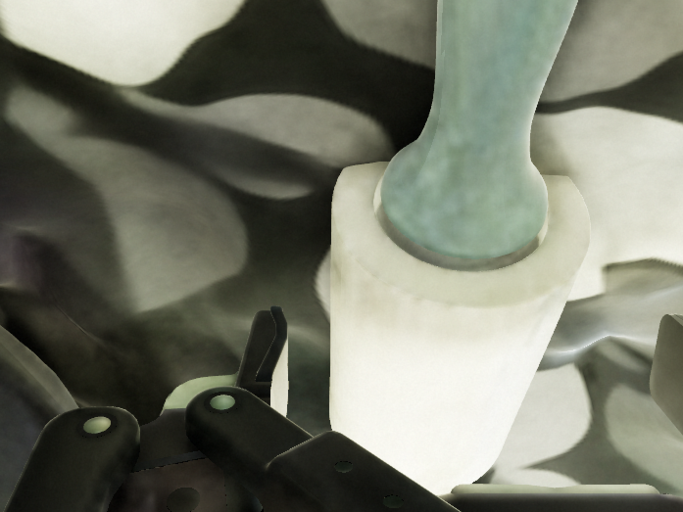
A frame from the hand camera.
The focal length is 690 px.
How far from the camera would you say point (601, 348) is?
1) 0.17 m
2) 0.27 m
2
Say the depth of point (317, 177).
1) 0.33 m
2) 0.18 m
2
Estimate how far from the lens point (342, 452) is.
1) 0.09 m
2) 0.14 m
1
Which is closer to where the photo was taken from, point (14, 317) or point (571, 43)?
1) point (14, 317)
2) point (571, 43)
2
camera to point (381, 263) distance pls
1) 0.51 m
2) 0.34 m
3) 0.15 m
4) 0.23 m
3
